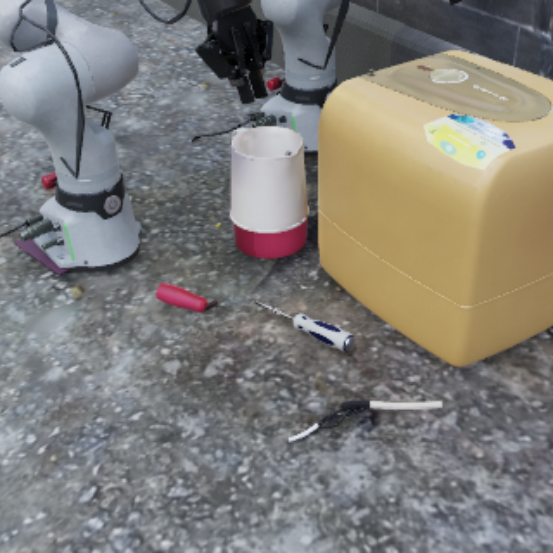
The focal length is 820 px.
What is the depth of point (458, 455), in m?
1.11
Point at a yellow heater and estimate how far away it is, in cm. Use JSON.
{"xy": [531, 225], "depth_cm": 115.8}
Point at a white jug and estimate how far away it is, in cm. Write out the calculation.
Position in the image: (272, 173)
Opposite edges: (269, 126), (269, 233)
Span in pixels = 233 − 126 = 107 px
Physical span ≈ 20.5 cm
Distance = focal length × physical span / span in pixels = 820 × 20.5 / 107 = 157.1 cm
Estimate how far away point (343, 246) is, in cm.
138.3
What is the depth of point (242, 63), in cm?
114.4
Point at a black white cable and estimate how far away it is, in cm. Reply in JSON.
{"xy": [377, 403], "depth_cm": 118.7}
